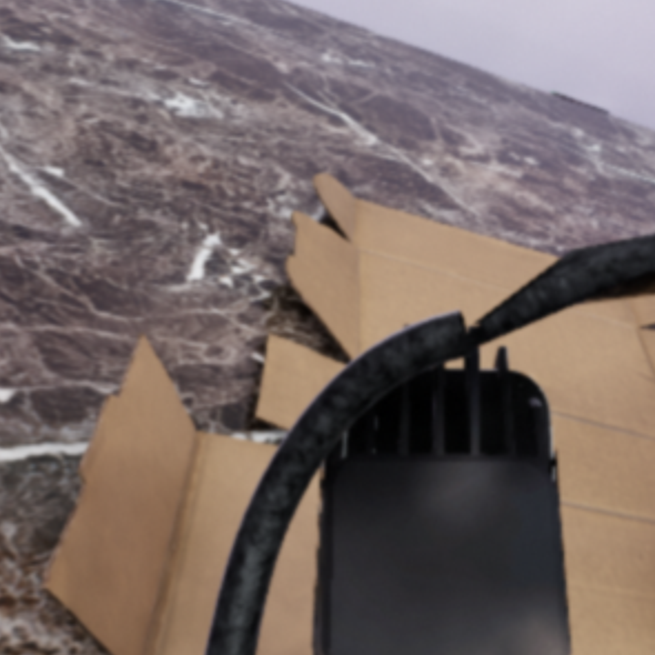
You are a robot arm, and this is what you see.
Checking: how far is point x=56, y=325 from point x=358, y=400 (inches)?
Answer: My estimate is 9.0 inches.
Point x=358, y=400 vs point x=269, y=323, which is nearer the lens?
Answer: Pretty sure it's point x=358, y=400.
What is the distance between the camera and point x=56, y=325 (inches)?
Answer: The camera is 11.7 inches from point x=56, y=325.
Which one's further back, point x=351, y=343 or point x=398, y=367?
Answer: Point x=351, y=343 lies farther out.
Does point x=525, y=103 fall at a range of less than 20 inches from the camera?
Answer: no
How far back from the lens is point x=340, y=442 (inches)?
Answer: 4.3 inches.
